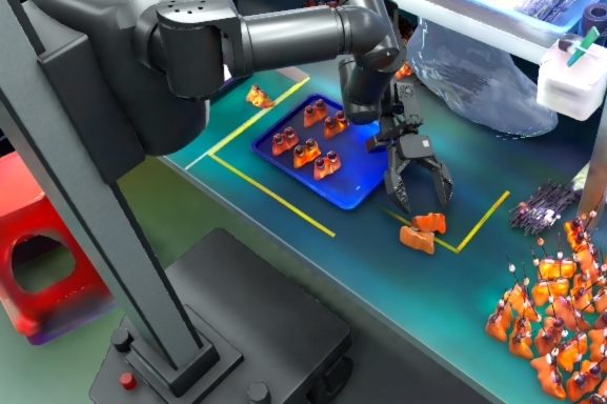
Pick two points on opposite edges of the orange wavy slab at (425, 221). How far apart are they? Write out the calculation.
True size ≈ 7.3 cm
Opposite edges: (410, 221), (444, 223)
Size in the image = √((444 - 410)² + (223 - 221)²) = 34 px
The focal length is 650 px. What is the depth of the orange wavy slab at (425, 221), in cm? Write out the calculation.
Distance = focal length × true size / size in the image = 650 × 7.3 / 34 = 139.6 cm
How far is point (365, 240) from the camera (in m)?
1.372
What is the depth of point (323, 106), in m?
1.611
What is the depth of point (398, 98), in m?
1.346
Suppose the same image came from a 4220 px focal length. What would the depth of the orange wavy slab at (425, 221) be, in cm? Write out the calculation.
Distance = focal length × true size / size in the image = 4220 × 7.3 / 34 = 906.1 cm
